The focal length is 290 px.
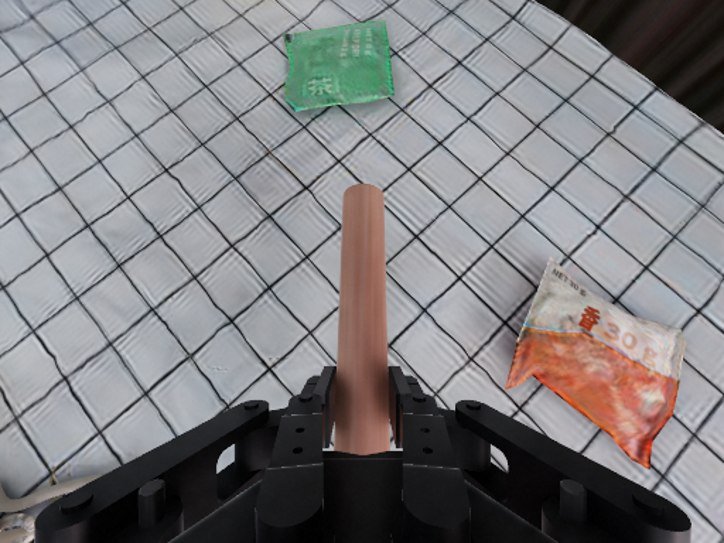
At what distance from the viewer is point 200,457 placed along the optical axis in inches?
3.15

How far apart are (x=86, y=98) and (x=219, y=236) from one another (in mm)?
192

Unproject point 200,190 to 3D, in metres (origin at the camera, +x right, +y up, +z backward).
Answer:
(-0.138, 0.069, -0.252)

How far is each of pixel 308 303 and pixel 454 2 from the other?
12.98 inches

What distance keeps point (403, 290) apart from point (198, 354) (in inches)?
6.40

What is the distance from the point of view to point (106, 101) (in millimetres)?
272

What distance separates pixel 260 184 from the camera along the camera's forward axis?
0.252 metres

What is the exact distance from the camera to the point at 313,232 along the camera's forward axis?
24.2cm

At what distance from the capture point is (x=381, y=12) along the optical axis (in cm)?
29.2

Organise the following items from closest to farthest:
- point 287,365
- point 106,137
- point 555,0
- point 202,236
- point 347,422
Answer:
point 347,422 → point 287,365 → point 202,236 → point 106,137 → point 555,0

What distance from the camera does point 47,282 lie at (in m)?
0.232

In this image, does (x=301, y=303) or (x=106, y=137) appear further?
(x=106, y=137)

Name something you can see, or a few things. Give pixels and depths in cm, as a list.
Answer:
- crumpled wrapper (591, 342): 18.9 cm
- green packet (361, 74): 26.0 cm
- wooden stick (365, 437): 12.7 cm

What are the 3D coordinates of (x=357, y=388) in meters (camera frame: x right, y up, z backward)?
(-0.002, -0.053, -0.134)

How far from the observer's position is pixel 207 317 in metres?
0.227

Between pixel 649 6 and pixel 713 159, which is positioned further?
pixel 649 6

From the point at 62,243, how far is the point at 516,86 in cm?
41.4

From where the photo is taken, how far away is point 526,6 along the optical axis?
28.4 cm
